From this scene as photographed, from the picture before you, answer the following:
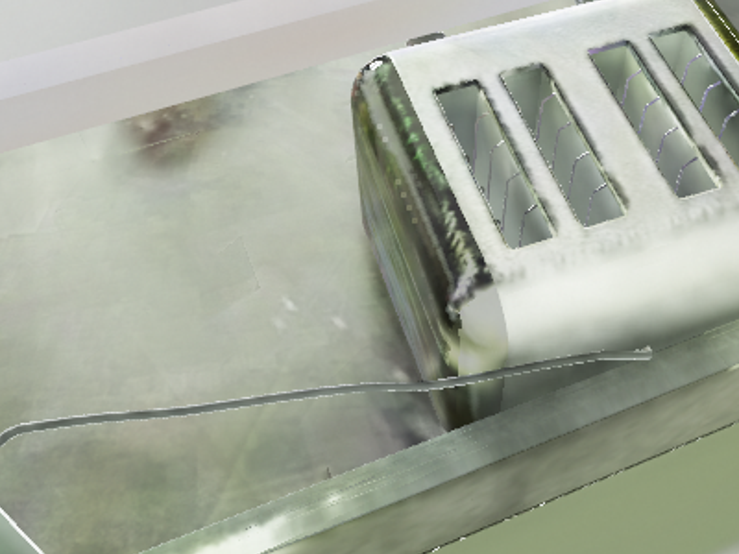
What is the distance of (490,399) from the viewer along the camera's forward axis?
0.652 meters

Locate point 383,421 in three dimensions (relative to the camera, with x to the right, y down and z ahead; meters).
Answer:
(0.010, 0.104, 0.744)

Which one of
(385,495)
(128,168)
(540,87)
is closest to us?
(385,495)

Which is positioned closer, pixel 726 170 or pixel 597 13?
pixel 726 170

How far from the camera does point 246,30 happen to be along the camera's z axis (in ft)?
0.936

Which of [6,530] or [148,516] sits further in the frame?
[148,516]

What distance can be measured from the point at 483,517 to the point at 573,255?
0.669ft

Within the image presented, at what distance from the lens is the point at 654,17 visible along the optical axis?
2.291 ft

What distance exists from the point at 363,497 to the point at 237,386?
18.9 cm

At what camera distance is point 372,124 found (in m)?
0.676

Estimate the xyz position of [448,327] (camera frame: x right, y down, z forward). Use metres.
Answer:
(0.047, 0.030, 0.606)

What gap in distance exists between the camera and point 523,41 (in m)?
0.690

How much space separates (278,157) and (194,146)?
0.242 feet

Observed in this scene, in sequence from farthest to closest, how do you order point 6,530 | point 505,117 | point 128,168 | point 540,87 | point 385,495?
1. point 128,168
2. point 540,87
3. point 505,117
4. point 385,495
5. point 6,530

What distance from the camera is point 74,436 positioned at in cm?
75.1

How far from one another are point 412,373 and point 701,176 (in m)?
0.258

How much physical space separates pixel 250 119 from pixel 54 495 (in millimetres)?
359

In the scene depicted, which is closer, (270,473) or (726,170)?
(726,170)

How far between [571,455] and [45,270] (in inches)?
17.31

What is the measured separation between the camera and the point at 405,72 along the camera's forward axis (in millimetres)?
678

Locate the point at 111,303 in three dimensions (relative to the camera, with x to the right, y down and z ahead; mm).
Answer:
(-198, 20, 811)

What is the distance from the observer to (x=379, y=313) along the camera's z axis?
79.5 cm

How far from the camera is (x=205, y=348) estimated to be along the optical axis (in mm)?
785
